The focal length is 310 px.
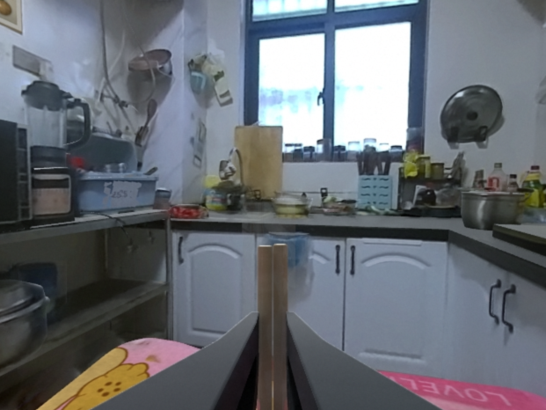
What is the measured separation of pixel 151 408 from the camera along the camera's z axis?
4.2cm

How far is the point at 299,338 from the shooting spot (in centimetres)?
7.4

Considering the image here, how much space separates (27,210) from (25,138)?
0.653 ft

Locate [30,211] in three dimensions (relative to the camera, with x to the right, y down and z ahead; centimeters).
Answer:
(-68.4, 1.8, 88.6)

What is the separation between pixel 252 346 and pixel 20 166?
3.397ft

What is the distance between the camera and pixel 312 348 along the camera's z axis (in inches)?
2.61

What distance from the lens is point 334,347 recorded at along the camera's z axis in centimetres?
6.7

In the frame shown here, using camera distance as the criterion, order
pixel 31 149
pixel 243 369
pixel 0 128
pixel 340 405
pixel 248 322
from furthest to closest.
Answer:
pixel 31 149 → pixel 0 128 → pixel 248 322 → pixel 243 369 → pixel 340 405

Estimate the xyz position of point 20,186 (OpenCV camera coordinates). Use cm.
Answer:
(-68.6, -5.0, 85.5)

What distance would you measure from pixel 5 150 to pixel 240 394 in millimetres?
1030

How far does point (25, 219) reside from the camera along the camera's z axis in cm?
87.3

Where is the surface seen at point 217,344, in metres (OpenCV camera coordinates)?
(-0.012, 0.031, 0.070)

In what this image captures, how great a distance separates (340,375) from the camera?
53 mm

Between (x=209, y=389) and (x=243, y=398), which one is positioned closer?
(x=209, y=389)

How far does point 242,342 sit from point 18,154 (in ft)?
3.421

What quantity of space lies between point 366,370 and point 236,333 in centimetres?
3.6

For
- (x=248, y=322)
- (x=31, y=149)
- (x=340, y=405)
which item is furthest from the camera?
(x=31, y=149)

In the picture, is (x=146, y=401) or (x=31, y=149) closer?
(x=146, y=401)

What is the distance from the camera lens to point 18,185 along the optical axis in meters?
0.850

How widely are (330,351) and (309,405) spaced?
0.052 feet

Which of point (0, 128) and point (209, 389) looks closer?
point (209, 389)

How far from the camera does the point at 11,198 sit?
834 mm

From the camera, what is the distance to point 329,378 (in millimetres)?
51
